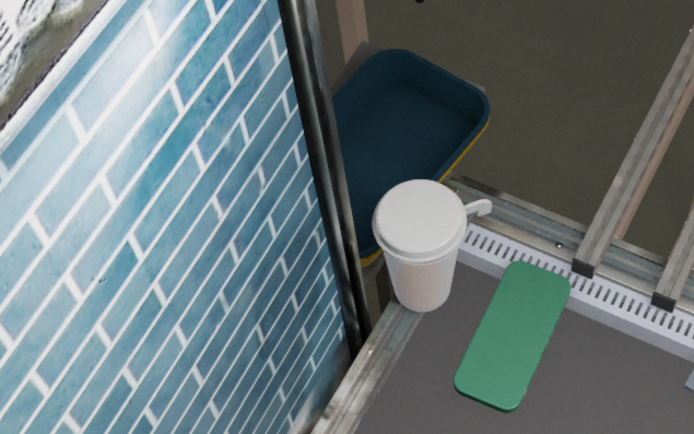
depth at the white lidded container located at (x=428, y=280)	4.7 feet
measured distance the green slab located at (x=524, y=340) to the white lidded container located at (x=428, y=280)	0.5 feet
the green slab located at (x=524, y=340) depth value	4.9 feet
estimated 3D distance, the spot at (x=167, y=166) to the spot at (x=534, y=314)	2.3 feet
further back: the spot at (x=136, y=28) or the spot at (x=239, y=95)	the spot at (x=239, y=95)
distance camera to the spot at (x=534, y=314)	5.0 feet
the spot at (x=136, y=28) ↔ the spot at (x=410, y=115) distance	3.0 feet
